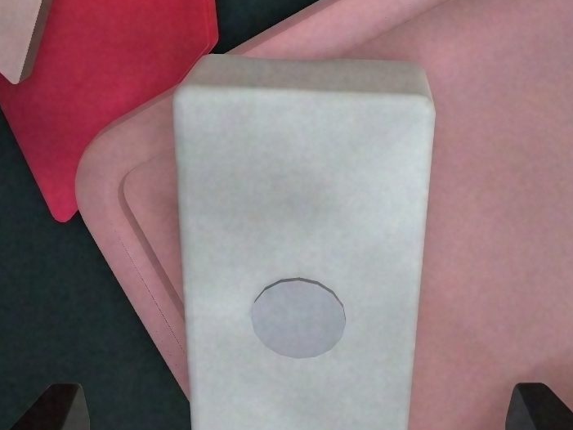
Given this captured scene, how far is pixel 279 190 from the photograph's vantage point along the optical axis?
0.392ft

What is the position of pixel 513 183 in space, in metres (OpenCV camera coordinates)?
(0.041, -0.006, 0.139)

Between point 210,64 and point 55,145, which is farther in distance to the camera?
point 55,145

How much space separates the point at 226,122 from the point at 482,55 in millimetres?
46

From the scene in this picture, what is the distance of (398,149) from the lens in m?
0.115

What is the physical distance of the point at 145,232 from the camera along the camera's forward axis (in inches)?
5.91

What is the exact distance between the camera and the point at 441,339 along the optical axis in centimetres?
15.5

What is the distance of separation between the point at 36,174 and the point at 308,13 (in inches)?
2.46

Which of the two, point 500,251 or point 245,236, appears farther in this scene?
point 500,251

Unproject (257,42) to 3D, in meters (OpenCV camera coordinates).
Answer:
(-0.005, -0.030, 0.131)

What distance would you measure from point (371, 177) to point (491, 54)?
33 millimetres

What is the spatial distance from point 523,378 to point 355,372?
44mm

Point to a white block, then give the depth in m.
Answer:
(290,367), 0.134 m

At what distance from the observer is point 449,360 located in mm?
157

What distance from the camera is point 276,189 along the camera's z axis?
11.9 centimetres

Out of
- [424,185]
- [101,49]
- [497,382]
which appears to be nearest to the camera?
[424,185]

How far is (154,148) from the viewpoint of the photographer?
0.454ft

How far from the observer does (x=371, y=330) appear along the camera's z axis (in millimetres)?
129
